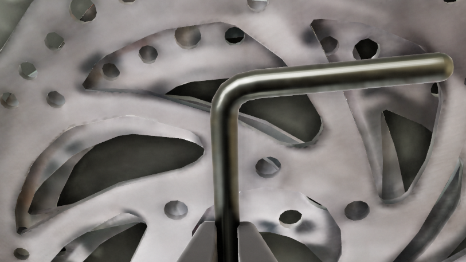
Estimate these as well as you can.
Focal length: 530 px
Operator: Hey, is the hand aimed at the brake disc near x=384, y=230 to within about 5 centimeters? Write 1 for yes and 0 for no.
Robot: 1
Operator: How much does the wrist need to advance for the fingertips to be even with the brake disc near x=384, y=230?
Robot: 0.4 inches
